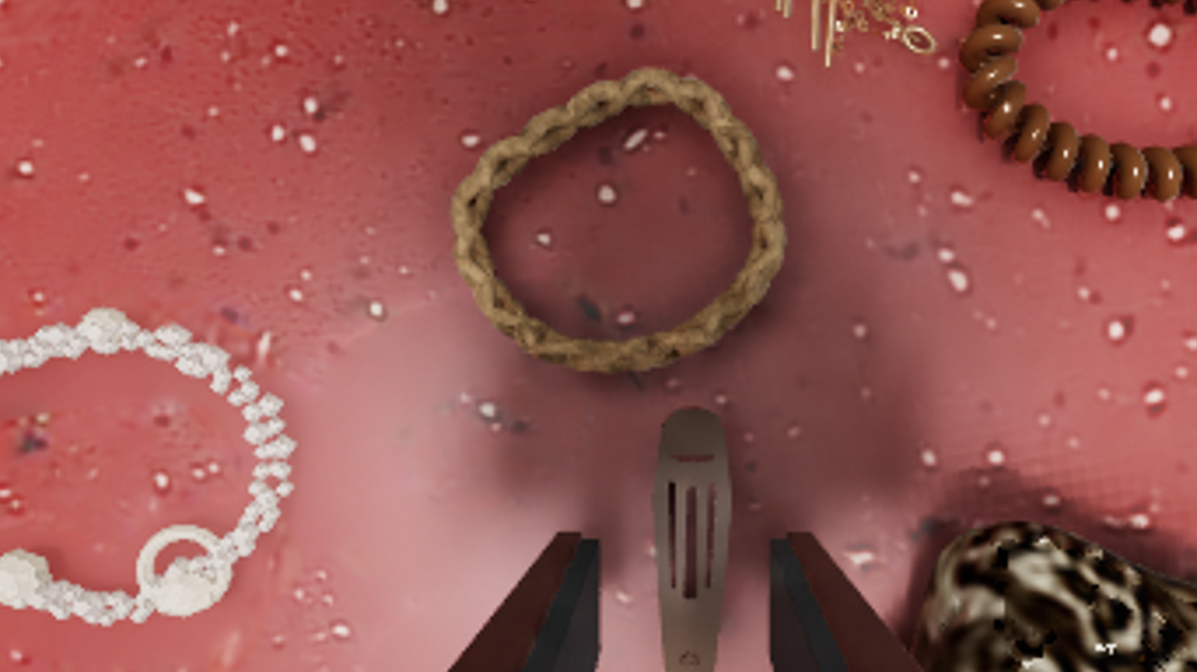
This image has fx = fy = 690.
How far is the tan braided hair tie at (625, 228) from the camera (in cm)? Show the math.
Physical size ≈ 5.7 cm
Opposite edges: (479, 307), (762, 155)
Apparent size = sqrt((762 - 479)^2 + (307 - 155)^2) = 321 px
Distance = focal length * physical size / apparent size = 690 * 5.7 / 321 = 12.3 cm
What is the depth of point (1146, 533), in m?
0.132
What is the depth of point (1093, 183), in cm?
12.1
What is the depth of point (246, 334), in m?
0.131
